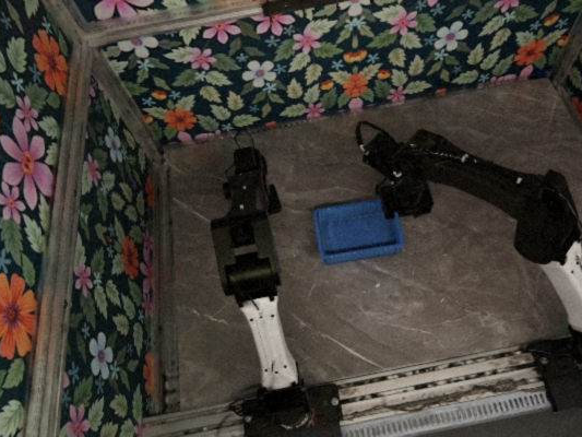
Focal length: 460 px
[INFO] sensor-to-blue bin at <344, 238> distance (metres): 1.136
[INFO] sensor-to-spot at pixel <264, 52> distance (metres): 1.143
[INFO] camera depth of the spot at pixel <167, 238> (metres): 1.218
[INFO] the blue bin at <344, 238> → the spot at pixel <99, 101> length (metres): 0.667
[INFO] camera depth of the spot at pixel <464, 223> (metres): 1.118
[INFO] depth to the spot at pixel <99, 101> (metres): 1.106
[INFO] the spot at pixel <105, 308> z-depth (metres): 0.952
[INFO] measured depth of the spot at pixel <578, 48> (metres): 1.223
